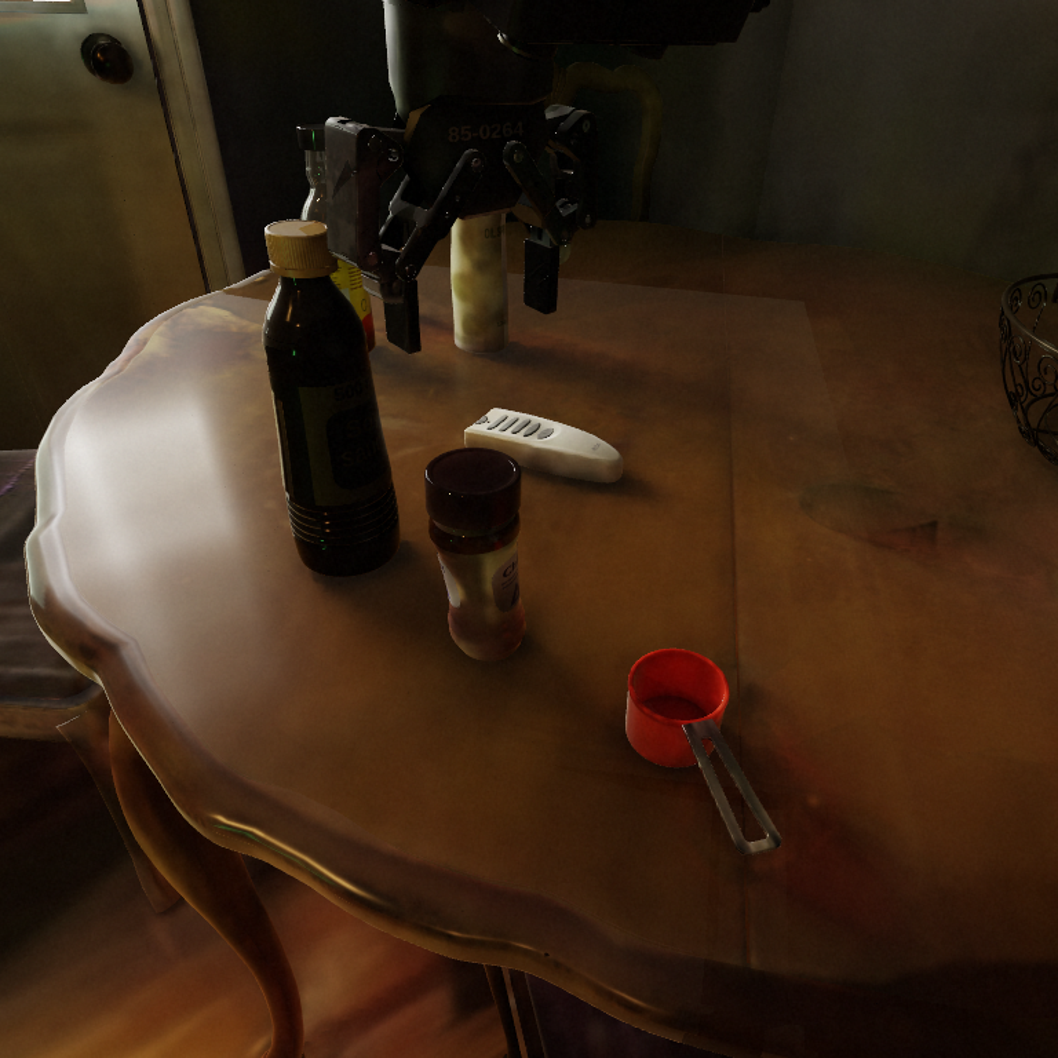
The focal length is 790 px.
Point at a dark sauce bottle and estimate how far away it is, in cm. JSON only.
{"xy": [329, 329], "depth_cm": 41.8}
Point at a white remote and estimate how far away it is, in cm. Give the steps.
Pixel: (543, 447)
Endpoints: (471, 426), (622, 464)
Apparent span = √((622 − 471)² + (464 − 426)²) = 156 px
Actual span ≈ 13.0 cm
Depth = focal length × actual span / apparent span = 790 × 13.0 / 156 = 65.8 cm
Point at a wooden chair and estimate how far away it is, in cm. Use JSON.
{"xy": [566, 81], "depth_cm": 151.2}
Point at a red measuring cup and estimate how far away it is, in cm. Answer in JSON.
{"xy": [674, 707], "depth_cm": 42.9}
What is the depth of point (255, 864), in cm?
114.2
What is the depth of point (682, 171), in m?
2.003
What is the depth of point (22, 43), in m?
1.162
